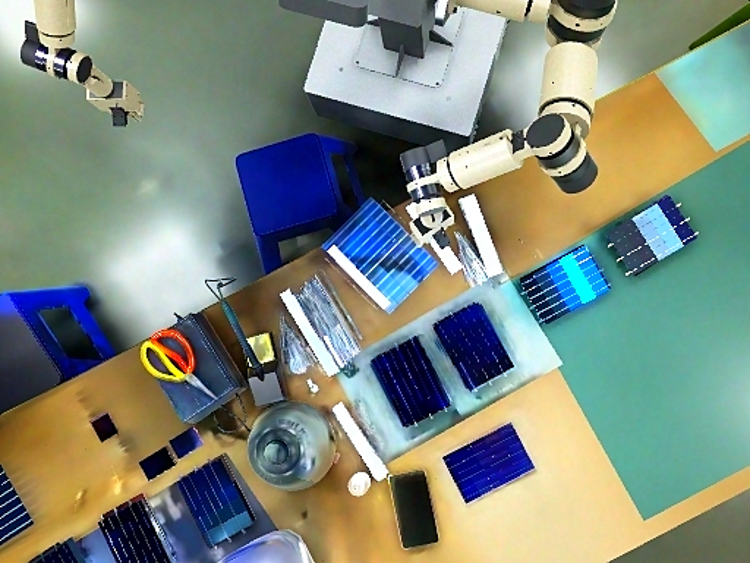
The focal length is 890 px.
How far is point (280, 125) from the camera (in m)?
2.833
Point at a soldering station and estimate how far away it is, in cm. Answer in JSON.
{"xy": [211, 370], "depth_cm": 190.8}
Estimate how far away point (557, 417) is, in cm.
194.0
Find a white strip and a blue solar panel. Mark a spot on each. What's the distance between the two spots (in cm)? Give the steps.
White strip: pixel (478, 225), depth ≈ 197.6 cm
Blue solar panel: pixel (381, 248), depth ≈ 200.7 cm
Gap across the image ≈ 22.0 cm
Depth gap = 200.7 - 197.6 = 3.1 cm
Straight-line distance = √(gap across the image² + depth gap²) = √(22.0² + 3.1²) = 22.2 cm
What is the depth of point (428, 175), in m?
1.623
